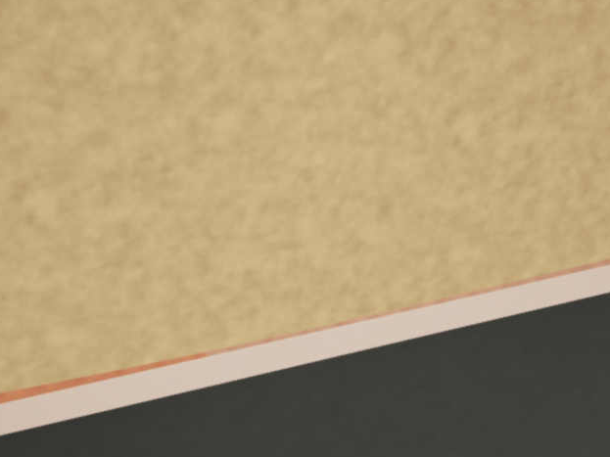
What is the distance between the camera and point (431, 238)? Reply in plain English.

Point (431, 238) sits 0.483 m from the camera.

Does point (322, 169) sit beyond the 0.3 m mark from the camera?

yes

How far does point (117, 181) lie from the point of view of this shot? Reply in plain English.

Point (117, 181) is at a depth of 0.427 m.

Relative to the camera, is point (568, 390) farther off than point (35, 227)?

yes

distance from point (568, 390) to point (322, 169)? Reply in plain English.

A string stretched from point (568, 390) to point (322, 169) would measure 0.150 m.

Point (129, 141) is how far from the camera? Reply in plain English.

In camera coordinates, point (129, 141) has a depth of 0.422 m.

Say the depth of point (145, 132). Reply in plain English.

From the viewpoint of this photo, point (145, 132) is 0.422 m away.

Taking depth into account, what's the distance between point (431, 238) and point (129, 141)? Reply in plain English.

The direct distance between point (431, 238) and point (129, 141) works out to 0.109 m.

